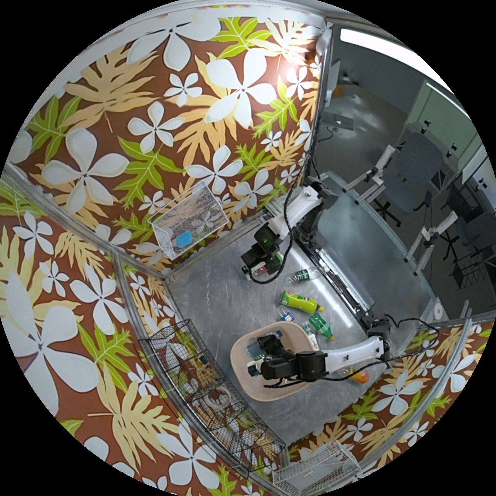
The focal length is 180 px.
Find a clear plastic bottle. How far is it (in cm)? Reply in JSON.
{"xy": [299, 276], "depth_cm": 78.0}
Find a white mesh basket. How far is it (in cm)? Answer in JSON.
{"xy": [168, 254], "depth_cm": 60.7}
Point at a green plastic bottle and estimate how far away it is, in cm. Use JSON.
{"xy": [316, 321], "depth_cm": 69.9}
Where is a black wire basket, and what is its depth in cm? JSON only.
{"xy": [173, 332], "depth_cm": 51.4}
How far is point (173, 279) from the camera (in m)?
0.90
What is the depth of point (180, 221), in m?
0.70
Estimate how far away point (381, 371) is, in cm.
58.7
